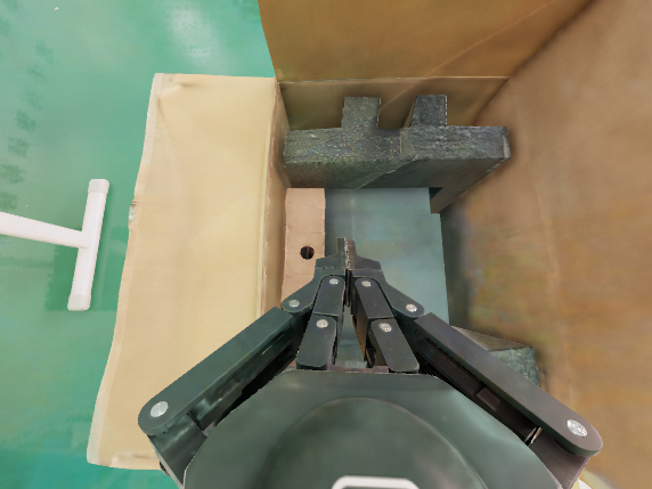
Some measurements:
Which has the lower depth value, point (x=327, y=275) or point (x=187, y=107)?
Point (x=327, y=275)
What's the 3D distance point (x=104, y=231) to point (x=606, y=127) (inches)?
52.1 in
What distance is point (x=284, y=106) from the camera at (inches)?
13.2 in
